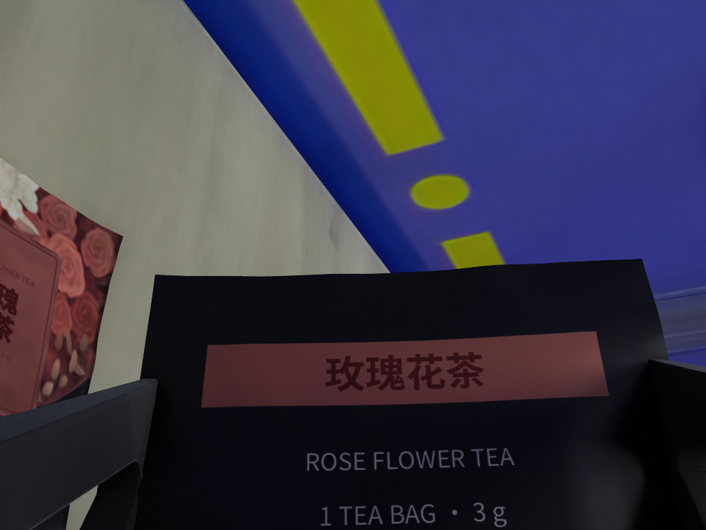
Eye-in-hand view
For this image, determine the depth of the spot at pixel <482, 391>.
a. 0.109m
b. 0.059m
a
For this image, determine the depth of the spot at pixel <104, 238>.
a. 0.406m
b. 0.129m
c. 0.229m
c
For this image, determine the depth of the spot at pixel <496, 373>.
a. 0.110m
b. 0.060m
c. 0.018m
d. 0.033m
a
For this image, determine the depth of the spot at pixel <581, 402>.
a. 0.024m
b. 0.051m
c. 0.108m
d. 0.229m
c
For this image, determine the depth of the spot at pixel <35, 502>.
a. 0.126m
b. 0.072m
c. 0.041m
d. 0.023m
b
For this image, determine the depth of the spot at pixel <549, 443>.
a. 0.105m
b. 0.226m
a
